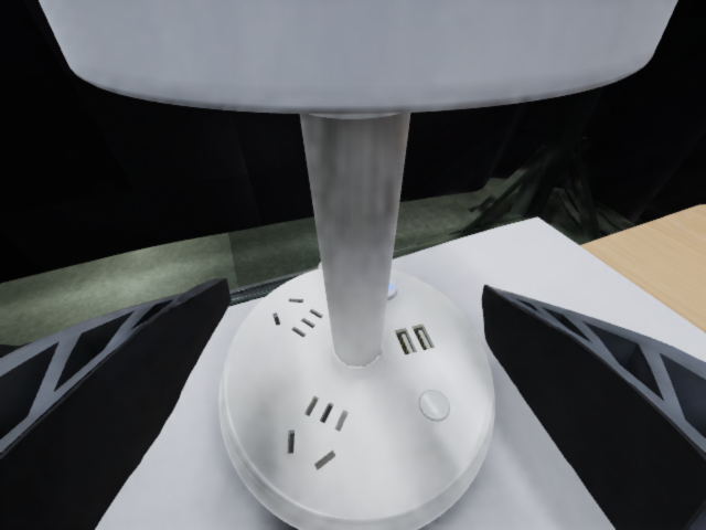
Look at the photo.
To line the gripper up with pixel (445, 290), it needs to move six centimetres to the right.
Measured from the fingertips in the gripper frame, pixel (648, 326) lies seventeen centimetres to the right, five centimetres down and six centimetres forward.
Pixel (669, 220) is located thirty-six centimetres from the end effector's fingertips.
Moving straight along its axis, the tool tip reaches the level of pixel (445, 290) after nine centimetres.
